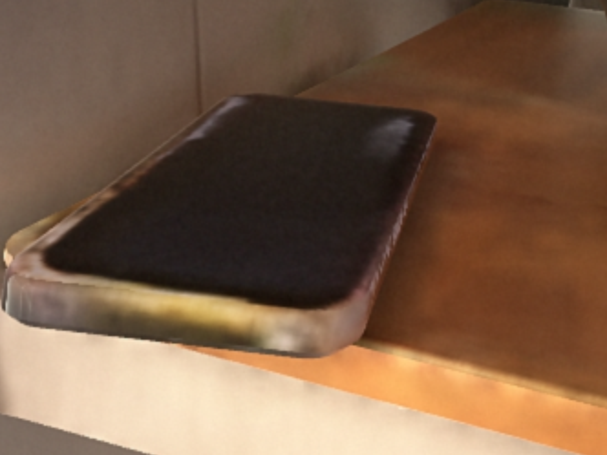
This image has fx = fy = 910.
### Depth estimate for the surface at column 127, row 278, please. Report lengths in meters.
0.201

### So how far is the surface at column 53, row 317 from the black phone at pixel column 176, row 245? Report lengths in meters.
0.032

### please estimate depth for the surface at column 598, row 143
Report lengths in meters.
0.334

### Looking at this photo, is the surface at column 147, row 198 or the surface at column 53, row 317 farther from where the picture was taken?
surface at column 147, row 198

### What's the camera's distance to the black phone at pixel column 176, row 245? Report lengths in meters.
0.217

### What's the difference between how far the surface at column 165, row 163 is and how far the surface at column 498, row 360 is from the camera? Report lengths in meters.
0.079

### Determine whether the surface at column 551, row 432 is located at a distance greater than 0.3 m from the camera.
Nope

